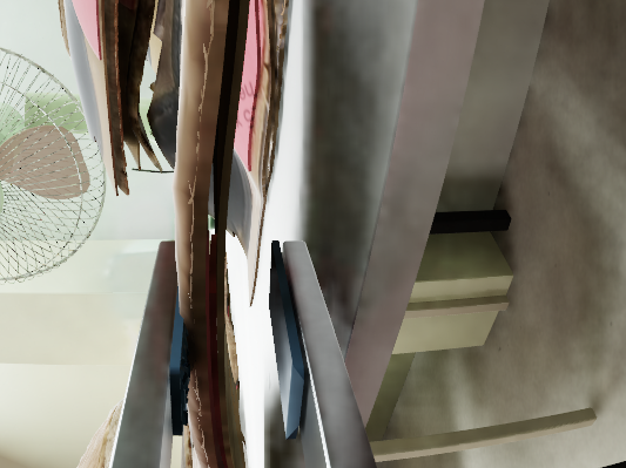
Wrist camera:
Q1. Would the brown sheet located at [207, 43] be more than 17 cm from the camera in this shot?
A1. no

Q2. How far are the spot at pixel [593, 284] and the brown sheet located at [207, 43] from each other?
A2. About 118.1 cm apart.

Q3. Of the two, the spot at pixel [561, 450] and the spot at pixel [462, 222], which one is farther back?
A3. Farther: the spot at pixel [462, 222]

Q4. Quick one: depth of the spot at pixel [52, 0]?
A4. 100.7 cm, roughly.

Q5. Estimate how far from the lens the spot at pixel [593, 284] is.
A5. I'd estimate 111.9 cm.

